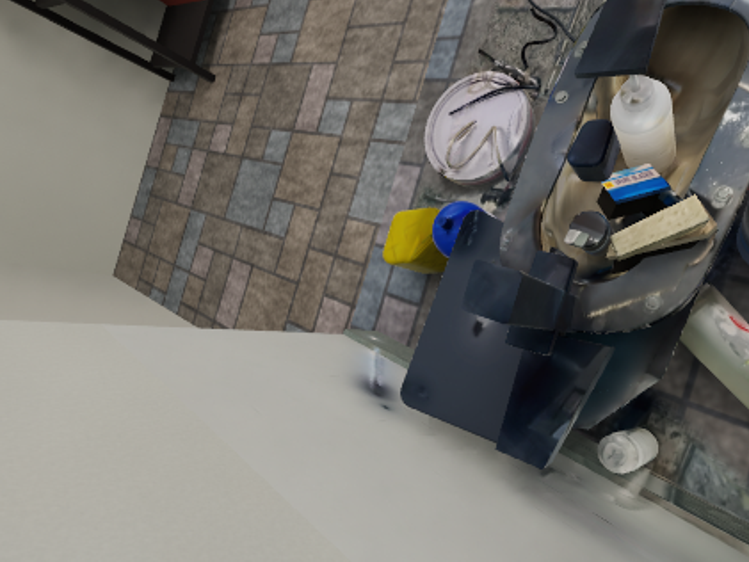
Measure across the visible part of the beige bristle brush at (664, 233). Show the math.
True size ≈ 10.5 cm
Edge pixels: (613, 259), (707, 212)
Apparent size = √((707 - 613)² + (259 - 212)²) = 105 px
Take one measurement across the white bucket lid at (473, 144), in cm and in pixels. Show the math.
True size ≈ 26.8 cm
Edge pixels: (454, 183), (507, 76)
Apparent size = √((507 - 454)² + (183 - 76)²) = 119 px
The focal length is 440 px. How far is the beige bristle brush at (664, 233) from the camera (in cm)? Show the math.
Distance = focal length · true size / apparent size = 440 · 10.5 / 105 = 44.0 cm
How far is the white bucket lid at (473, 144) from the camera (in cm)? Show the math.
Distance = focal length · true size / apparent size = 440 · 26.8 / 119 = 99.1 cm
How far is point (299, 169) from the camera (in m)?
1.439
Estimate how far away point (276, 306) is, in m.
1.399
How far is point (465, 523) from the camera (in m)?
0.455
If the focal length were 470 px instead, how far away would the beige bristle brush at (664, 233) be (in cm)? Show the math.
Distance = focal length · true size / apparent size = 470 · 10.5 / 105 = 47.0 cm
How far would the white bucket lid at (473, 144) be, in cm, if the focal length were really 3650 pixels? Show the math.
Distance = focal length · true size / apparent size = 3650 · 26.8 / 119 = 822.0 cm
